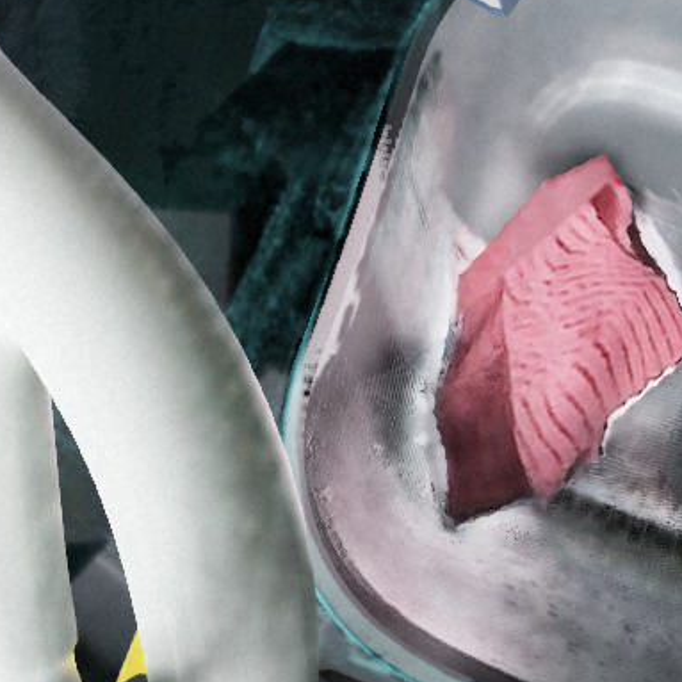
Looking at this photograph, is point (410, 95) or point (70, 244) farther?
point (410, 95)

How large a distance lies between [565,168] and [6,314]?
0.33 meters

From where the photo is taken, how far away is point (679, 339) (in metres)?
0.33

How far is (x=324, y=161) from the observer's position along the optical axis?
0.24 meters

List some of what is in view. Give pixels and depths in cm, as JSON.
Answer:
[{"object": "pink cloth", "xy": [565, 333], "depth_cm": 33.2}, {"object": "white loop handle", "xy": [161, 374], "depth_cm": 8.0}]

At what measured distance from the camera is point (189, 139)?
0.26 meters

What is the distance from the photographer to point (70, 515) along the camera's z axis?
0.30 meters

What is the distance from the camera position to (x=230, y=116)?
0.836ft

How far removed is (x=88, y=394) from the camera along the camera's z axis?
80 millimetres

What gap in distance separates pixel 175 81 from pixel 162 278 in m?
0.21

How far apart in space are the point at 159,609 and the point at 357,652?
19.2 cm

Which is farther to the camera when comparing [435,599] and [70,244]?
[435,599]

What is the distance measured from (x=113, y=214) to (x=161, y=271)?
0.01 meters

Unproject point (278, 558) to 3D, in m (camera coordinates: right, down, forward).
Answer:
(-0.007, 0.027, 0.082)

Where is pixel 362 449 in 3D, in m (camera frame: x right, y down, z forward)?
(0.011, 0.053, 0.330)

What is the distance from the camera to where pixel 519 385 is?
1.136 feet

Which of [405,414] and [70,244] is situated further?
[405,414]

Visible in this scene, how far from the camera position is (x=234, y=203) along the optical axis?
0.26 meters
